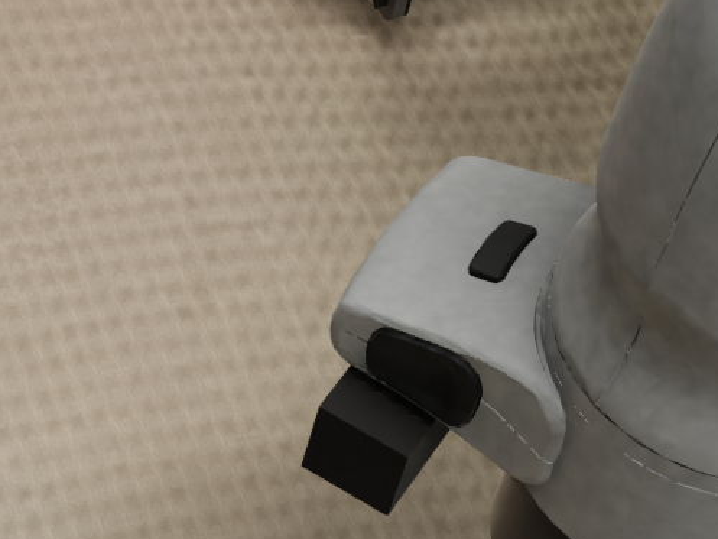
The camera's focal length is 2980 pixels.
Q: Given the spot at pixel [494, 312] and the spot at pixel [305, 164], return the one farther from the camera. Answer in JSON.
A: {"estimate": "spot at pixel [305, 164]"}
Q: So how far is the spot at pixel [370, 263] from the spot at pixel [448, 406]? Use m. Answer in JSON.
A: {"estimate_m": 0.040}
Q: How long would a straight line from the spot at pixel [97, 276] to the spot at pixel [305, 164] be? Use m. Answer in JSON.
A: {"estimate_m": 0.090}
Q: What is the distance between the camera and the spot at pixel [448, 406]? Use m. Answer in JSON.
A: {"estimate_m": 0.713}
